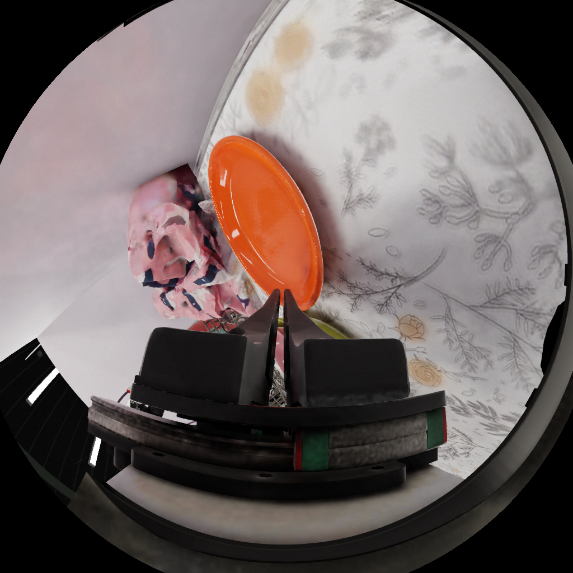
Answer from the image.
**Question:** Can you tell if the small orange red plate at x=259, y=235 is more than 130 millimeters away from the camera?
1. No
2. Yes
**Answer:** 2

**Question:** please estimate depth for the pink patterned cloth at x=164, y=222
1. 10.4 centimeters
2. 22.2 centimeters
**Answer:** 2

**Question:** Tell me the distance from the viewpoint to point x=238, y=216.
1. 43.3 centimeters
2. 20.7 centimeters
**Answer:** 2

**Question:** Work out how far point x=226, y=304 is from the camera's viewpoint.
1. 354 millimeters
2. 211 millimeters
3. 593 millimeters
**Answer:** 1

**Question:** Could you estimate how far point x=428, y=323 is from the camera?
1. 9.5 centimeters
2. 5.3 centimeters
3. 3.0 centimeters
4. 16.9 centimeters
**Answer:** 1

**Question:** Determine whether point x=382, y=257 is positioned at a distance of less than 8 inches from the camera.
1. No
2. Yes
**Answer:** 2

